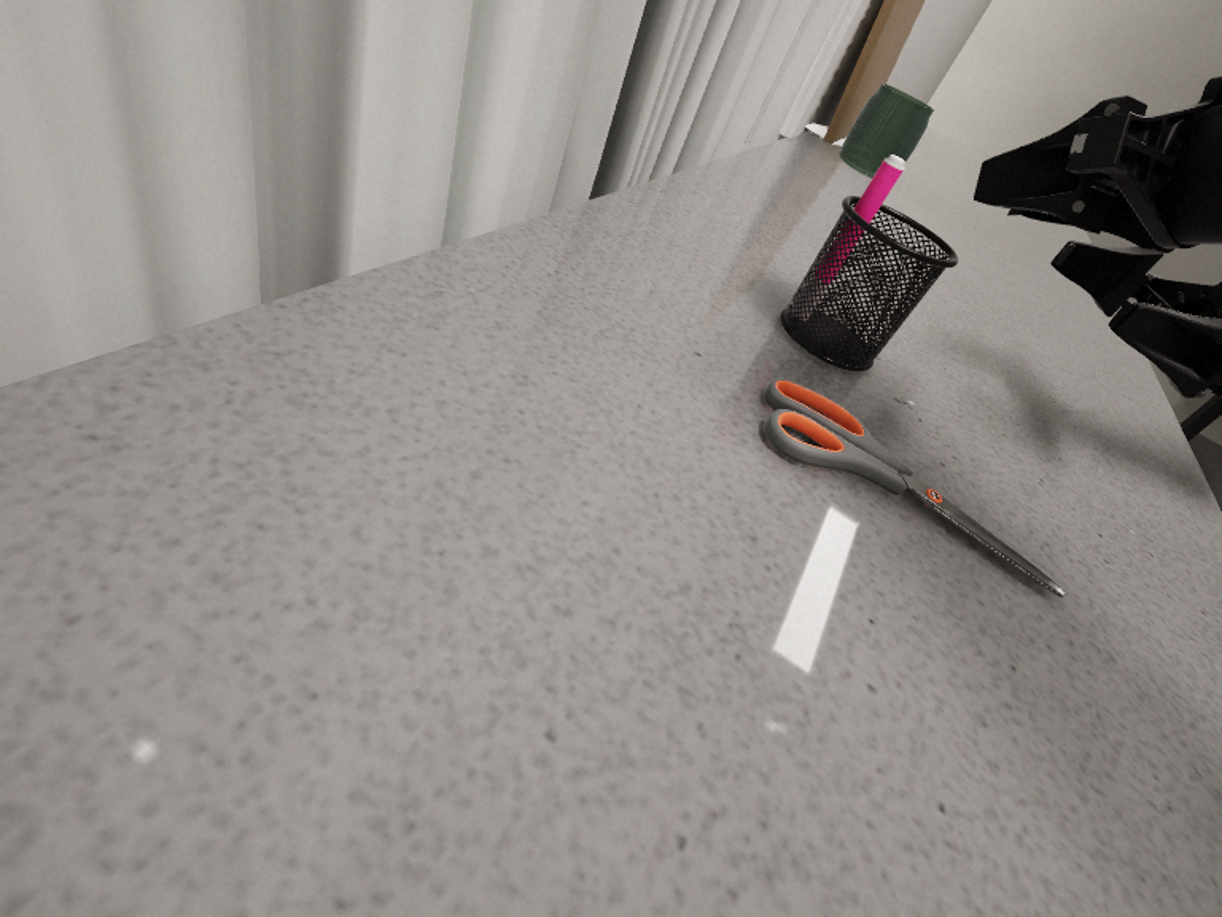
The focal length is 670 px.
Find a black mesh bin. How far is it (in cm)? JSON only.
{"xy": [818, 347], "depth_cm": 50.9}
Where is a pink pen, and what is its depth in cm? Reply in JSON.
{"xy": [882, 190], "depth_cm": 47.5}
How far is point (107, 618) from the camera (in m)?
0.20
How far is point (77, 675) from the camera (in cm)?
18.4
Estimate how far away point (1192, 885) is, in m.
0.27
